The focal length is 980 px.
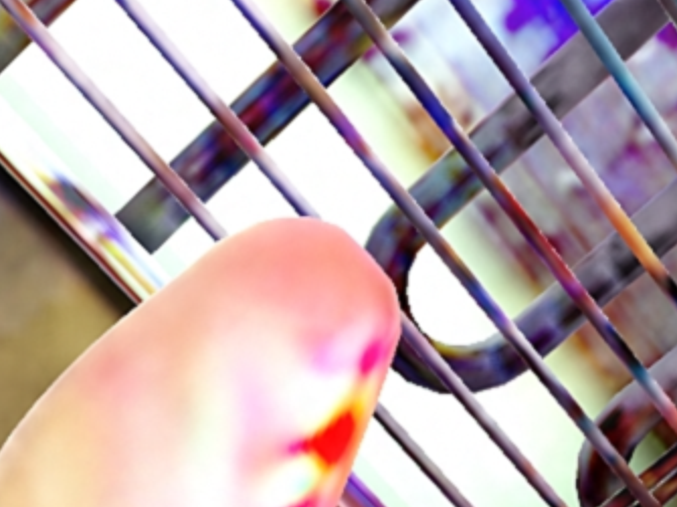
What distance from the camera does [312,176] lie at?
1.255 feet

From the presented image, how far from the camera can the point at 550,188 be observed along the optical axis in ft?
1.35

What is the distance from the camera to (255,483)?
0.12m

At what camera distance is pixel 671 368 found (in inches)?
10.10

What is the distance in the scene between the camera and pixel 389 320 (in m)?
0.14

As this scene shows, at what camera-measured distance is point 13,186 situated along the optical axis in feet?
0.63

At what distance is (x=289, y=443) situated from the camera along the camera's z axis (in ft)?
0.40

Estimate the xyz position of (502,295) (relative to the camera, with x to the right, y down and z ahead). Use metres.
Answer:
(0.065, 0.018, 0.414)

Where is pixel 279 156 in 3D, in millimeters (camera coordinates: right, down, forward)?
(-23, -36, 378)

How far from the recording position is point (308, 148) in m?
0.38

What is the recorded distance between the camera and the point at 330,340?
125 mm
